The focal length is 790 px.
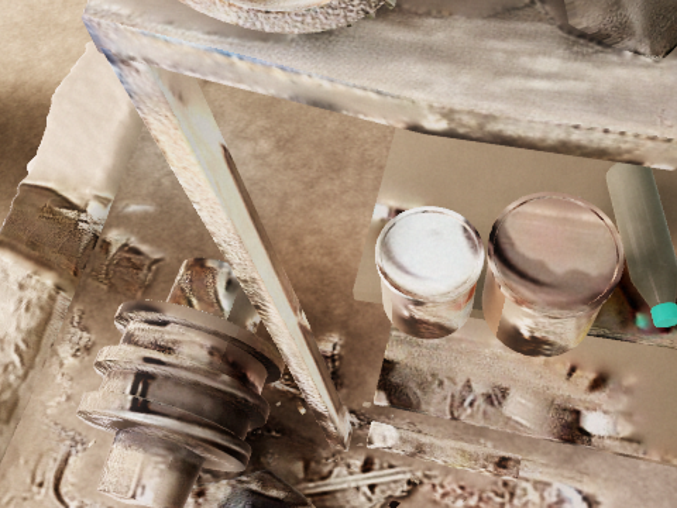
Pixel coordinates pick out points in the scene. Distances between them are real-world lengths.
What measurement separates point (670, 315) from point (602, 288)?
0.096 meters

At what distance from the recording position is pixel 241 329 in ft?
3.451

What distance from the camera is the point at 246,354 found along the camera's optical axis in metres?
1.075

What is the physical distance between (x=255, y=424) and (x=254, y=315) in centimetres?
15.3

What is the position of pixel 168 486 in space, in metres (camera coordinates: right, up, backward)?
(-0.216, -0.296, -1.020)

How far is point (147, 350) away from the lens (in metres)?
1.019

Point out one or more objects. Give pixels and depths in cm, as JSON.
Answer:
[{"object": "white lidded tin", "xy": [433, 242], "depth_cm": 62.6}, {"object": "brown tin", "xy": [567, 246], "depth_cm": 60.3}, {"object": "little bottle", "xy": [635, 196], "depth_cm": 68.2}]

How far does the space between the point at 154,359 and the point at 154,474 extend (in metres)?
0.147

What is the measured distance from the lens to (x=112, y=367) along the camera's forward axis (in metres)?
1.058

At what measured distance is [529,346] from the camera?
0.646 metres

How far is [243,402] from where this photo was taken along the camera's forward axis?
41.00 inches

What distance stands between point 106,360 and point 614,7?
84.1cm

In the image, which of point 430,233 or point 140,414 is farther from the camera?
point 140,414

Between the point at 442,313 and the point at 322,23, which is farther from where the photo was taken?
the point at 442,313

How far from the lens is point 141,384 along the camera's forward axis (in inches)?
40.16

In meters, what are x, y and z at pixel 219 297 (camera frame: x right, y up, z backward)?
(-0.166, -0.060, -1.112)

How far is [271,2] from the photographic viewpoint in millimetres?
378

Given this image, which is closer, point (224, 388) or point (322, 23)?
point (322, 23)
